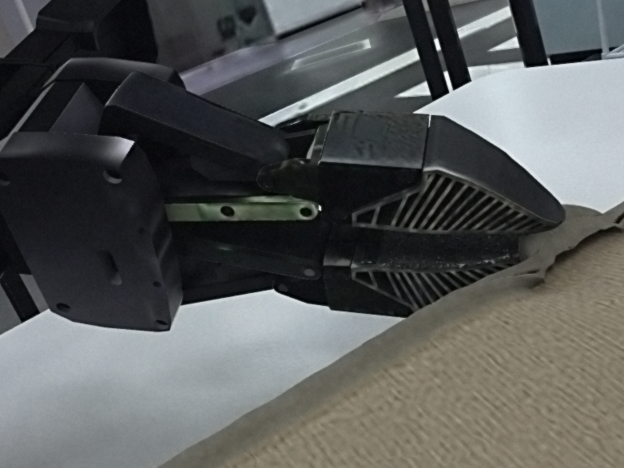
> Tell me the distance between the camera and the post seen at (520, 9). (Unit: mm) Use a full sentence.
The post seen at (520, 9) has a depth from the camera of 1999 mm.
> What depth does the camera see the point at (314, 141) at, in mm? Use a full sentence.
The distance between the lens and the point at (314, 141) is 232 mm.
> distance camera the point at (375, 265)
(Unit: mm) Use a full sentence.
Looking through the camera, the point at (375, 265) is about 245 mm away.
> How far is the point at (113, 393) from me, looking through this camera, in mm? Use a full sentence.
In this image, the depth of the point at (113, 393) is roughly 369 mm.
> Is the point at (323, 120) or is the point at (510, 464) the farther one from the camera? Use a full sentence.
Out of the point at (323, 120) and the point at (510, 464), the one further from the camera is the point at (323, 120).
> How far is the point at (548, 358) from me, looking through this camera, in mm? Use a full sentence.
The point at (548, 358) is at a depth of 181 mm.
